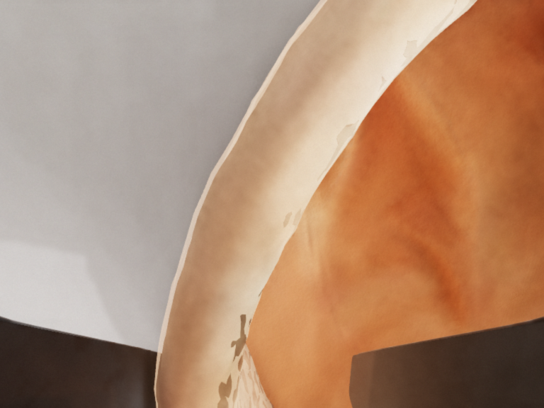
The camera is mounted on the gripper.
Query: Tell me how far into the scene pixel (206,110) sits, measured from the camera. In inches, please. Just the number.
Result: 5.0
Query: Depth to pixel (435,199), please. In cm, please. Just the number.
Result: 13.3
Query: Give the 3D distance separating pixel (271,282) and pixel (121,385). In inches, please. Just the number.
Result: 3.1
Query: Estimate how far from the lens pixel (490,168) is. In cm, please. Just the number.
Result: 12.5
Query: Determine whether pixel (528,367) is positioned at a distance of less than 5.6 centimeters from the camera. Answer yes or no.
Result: Yes.
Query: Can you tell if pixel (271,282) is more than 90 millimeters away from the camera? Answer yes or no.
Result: Yes.
